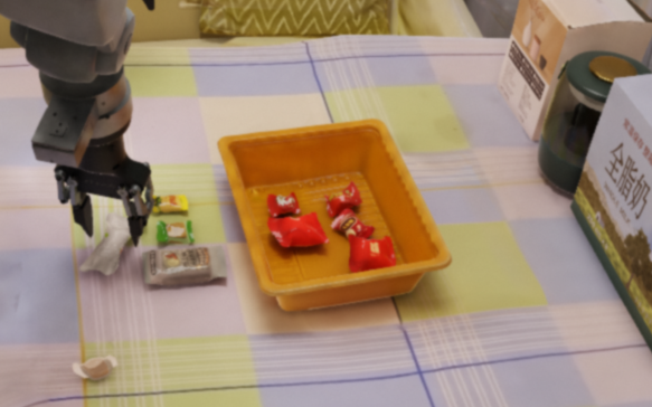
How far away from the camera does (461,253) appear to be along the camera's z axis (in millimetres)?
1207

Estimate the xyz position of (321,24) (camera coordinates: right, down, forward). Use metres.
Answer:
(-0.009, -0.355, 2.103)

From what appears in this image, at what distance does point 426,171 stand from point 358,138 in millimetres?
104

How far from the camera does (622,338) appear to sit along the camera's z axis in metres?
1.13

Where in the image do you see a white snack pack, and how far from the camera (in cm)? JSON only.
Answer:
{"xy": [121, 230], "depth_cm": 115.9}

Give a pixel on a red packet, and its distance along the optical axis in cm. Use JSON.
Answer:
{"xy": [310, 234], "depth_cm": 116.9}

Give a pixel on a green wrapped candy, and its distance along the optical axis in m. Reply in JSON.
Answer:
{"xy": [176, 235], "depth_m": 1.173}

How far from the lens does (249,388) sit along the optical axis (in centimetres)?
103.2

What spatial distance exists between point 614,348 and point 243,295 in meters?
0.40

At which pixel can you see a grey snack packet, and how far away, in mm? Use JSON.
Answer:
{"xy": [179, 264], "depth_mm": 1125}

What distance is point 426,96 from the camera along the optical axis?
1.44 m

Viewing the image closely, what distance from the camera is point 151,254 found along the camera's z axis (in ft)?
3.72

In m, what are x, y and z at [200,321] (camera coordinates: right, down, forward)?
(-0.129, 0.121, 1.096)

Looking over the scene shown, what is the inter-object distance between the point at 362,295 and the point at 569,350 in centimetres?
22.3

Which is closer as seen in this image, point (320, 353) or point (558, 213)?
point (320, 353)

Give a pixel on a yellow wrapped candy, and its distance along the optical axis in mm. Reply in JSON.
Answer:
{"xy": [181, 201], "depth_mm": 1222}

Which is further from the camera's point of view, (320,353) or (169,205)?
(169,205)

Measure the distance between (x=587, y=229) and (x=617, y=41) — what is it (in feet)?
0.81

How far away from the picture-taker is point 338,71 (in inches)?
57.71

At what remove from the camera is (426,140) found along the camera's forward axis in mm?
1366

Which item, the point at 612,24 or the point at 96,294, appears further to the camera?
the point at 612,24

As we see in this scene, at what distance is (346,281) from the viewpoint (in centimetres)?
106.8
